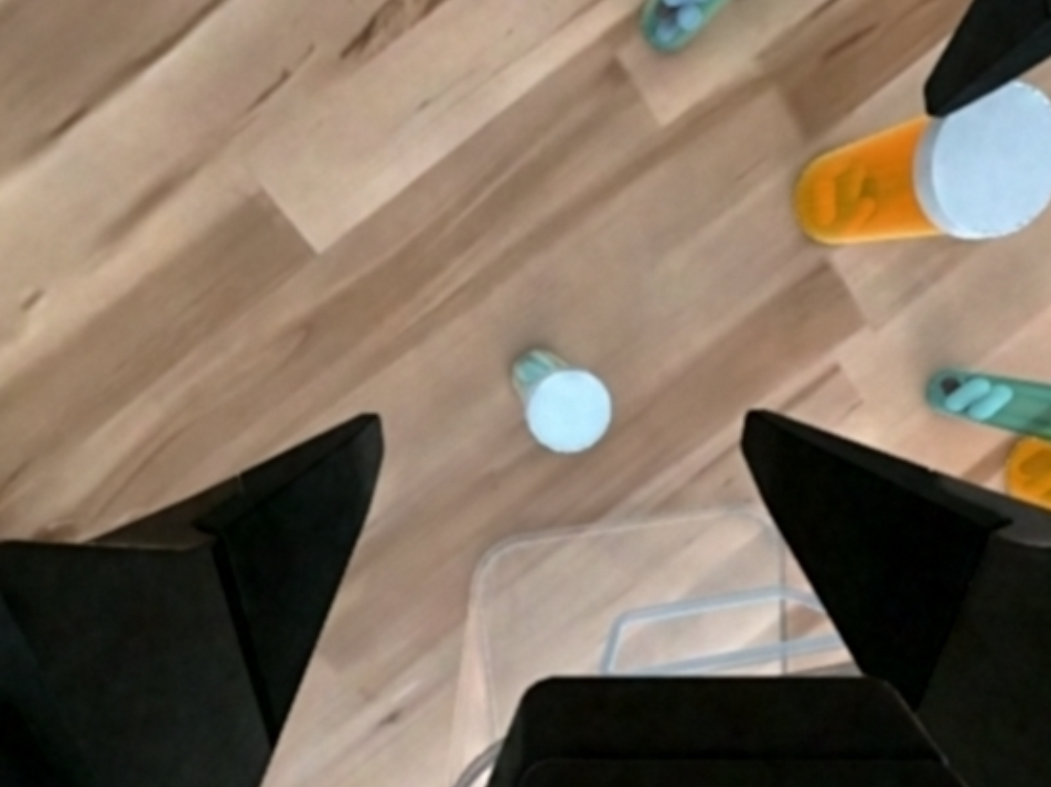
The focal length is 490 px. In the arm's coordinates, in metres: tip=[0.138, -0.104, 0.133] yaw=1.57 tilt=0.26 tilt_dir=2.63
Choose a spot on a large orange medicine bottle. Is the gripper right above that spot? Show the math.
Large orange medicine bottle: at (837, 184)
Spot straight below the gripper: (534, 398)
Error right in the image ~ 0.124 m
Error up in the image ~ 0.070 m
Image right, in the arm's axes = (cos(yaw), sin(yaw)) = (cos(1.57), sin(1.57)) = (0.001, 1.000)
Image up, in the arm's axes = (-sin(yaw), cos(yaw)) = (-1.000, 0.001)
Move = error right * image right + error up * image up = 0.124 * (0.001, 1.000) + 0.070 * (-1.000, 0.001) = (-0.070, 0.124) m
Target = tip + move = (0.138, -0.104) + (-0.070, 0.124) = (0.068, 0.020) m
Distance to move = sqrt((-0.070)**2 + 0.124**2) = 0.142 m
Lined up (within 0.02 m)? 0.142 >= 0.02, so no
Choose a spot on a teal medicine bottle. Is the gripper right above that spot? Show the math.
Teal medicine bottle: at (1002, 396)
Spot straight below the gripper: (534, 398)
Error right in the image ~ 0.197 m
Error up in the image ~ -0.015 m
Image right, in the arm's axes = (cos(yaw), sin(yaw)) = (cos(1.57), sin(1.57)) = (0.001, 1.000)
Image up, in the arm's axes = (-sin(yaw), cos(yaw)) = (-1.000, 0.001)
Move = error right * image right + error up * image up = 0.197 * (0.001, 1.000) + (-0.015) * (-1.000, 0.001) = (0.015, 0.197) m
Target = tip + move = (0.138, -0.104) + (0.015, 0.197) = (0.153, 0.093) m
Distance to move = sqrt(0.015**2 + 0.197**2) = 0.198 m
Lined up (within 0.02 m)? 0.198 >= 0.02, so no
